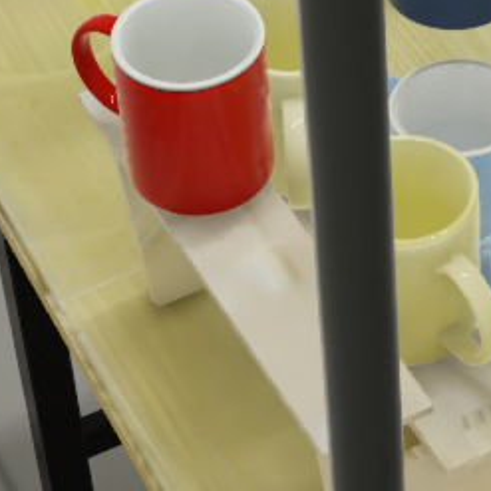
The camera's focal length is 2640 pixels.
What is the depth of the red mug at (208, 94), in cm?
140.4
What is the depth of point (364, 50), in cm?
65.3
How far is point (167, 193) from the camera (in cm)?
139.6
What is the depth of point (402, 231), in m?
1.441
